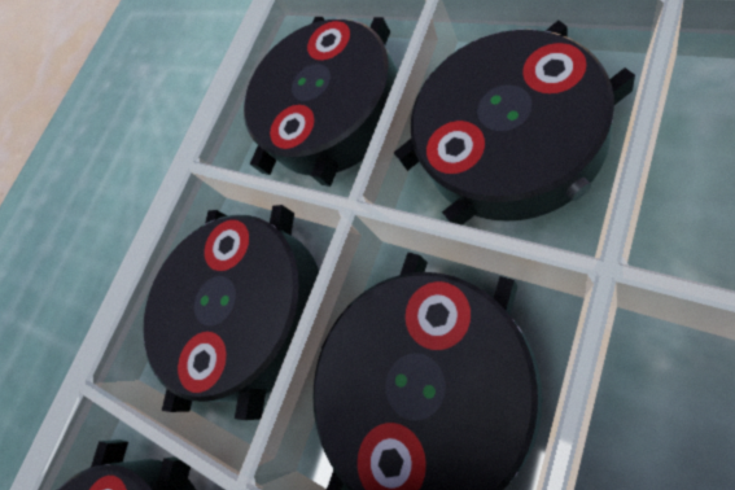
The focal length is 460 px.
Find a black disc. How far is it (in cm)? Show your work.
Location: (408, 429)
Opposite edges: (315, 375), (541, 383)
Apparent size = sqrt((541 - 315)^2 + (383 - 375)^2) = 226 px
Physical size ≈ 4.5 cm
Distance from the camera = focal length * physical size / apparent size = 460 * 4.5 / 226 = 9.2 cm
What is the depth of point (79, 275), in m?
0.154
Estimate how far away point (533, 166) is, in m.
0.097
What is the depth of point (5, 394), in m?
0.146
